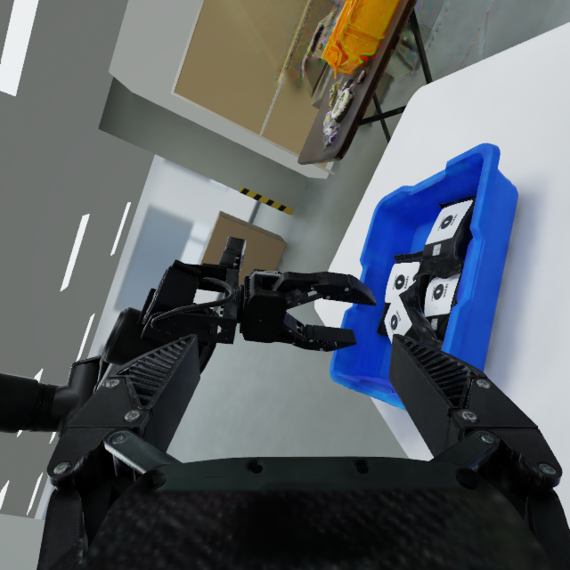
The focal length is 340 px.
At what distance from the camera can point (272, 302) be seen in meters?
0.40

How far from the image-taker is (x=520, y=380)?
1.135 ft

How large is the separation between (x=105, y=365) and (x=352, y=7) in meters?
1.36

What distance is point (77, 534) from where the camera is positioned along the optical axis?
0.08m

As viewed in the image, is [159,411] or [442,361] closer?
[159,411]

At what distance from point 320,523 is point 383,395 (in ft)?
1.26

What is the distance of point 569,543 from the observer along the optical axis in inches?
3.08

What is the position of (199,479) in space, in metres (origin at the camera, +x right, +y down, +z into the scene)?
(-0.018, 0.041, 0.073)

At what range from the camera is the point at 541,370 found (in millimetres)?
332

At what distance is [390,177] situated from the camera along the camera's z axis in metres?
0.77

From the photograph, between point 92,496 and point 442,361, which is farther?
point 442,361

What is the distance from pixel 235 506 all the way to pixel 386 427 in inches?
69.18

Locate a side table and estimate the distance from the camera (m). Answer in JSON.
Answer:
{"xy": [315, 150], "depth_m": 1.628}

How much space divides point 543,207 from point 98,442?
0.47 m

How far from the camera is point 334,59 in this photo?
142.4 cm

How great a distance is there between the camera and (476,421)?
110 millimetres

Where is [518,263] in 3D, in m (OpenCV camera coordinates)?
(0.268, -0.025, 0.394)

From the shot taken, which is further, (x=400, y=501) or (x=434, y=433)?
(x=434, y=433)
